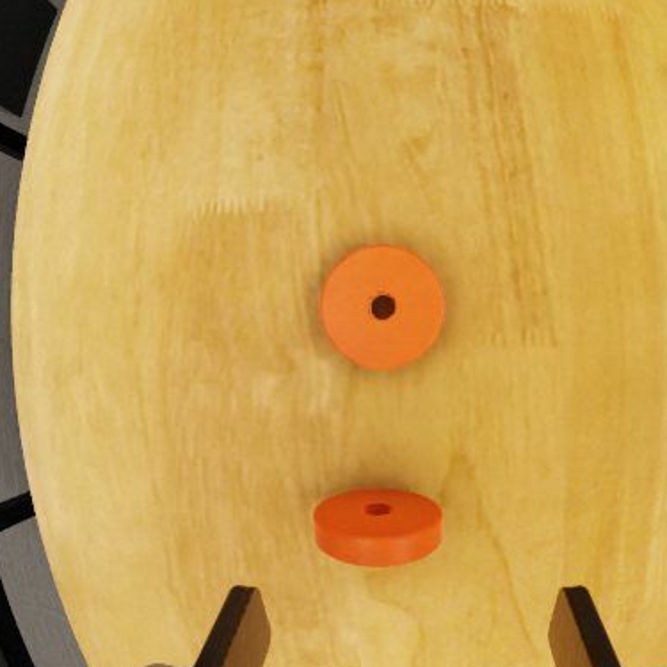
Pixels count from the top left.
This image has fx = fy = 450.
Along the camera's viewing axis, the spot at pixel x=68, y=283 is 164 millimetres out.
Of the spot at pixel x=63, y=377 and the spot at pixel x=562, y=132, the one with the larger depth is the spot at pixel x=63, y=377.
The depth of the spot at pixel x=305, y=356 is 147 millimetres.
